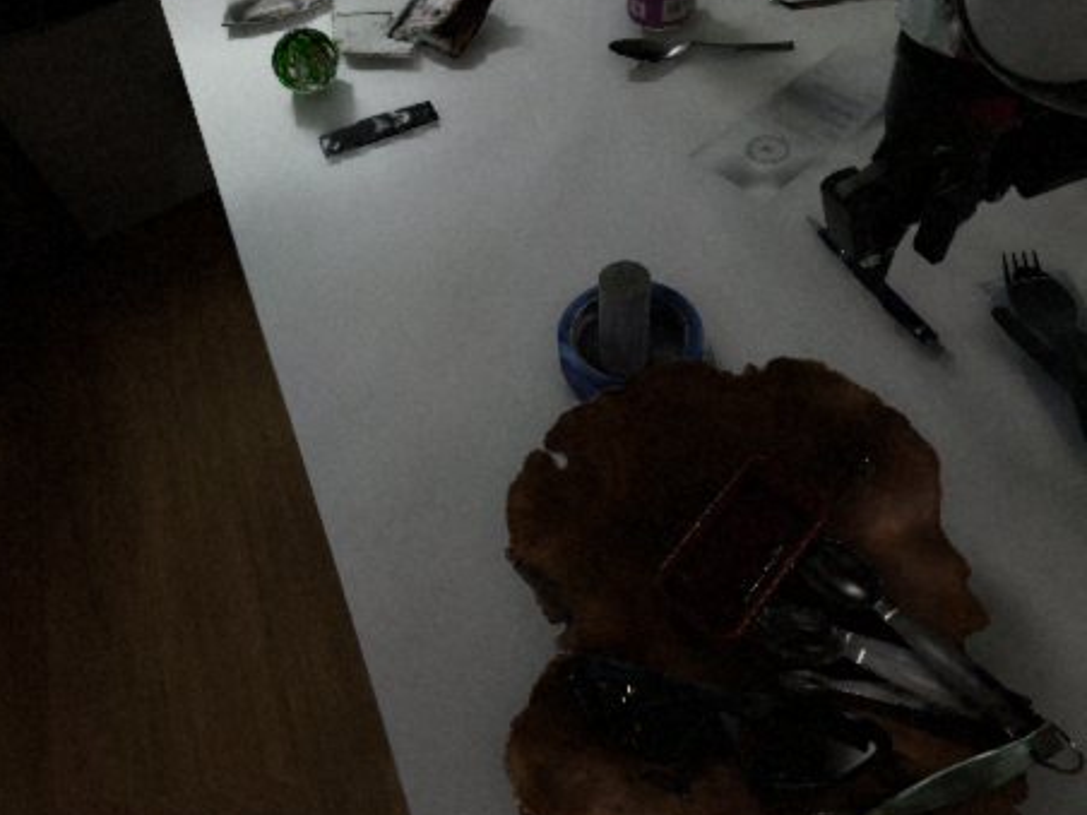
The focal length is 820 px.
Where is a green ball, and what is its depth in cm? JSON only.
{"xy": [309, 61], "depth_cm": 76.5}
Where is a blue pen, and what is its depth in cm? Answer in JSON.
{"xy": [912, 328], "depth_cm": 54.0}
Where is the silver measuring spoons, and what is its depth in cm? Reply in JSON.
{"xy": [927, 686], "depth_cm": 38.2}
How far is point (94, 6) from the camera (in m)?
1.51
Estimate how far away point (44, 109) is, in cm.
159.7
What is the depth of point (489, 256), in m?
0.64
